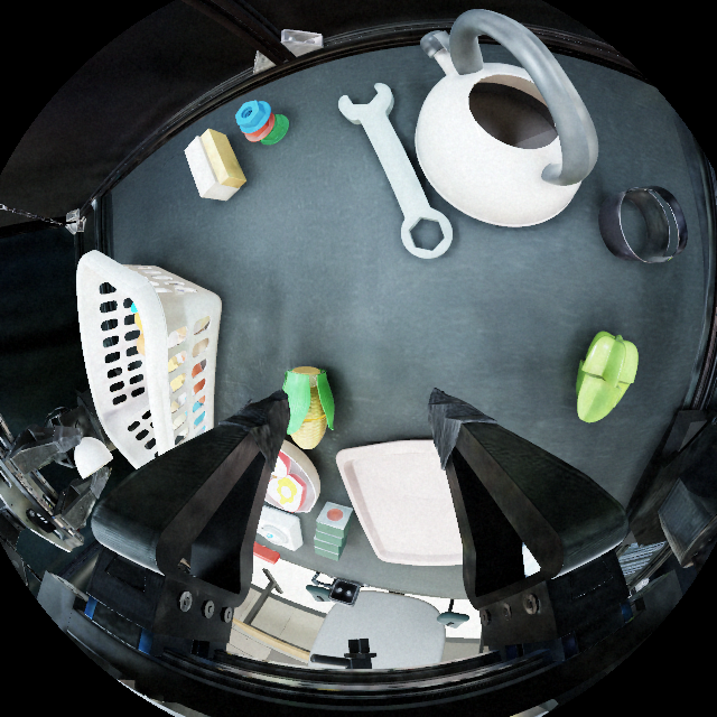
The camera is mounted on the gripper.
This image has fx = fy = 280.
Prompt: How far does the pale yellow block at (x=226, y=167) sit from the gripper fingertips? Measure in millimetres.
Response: 233 millimetres

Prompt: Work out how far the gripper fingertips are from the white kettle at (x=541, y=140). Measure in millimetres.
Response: 229 millimetres

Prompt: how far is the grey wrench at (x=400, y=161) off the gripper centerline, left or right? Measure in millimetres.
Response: 31 millimetres to the right

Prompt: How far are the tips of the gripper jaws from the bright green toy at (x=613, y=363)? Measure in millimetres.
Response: 183 millimetres

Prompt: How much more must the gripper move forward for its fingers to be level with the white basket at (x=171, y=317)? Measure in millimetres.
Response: 98 millimetres

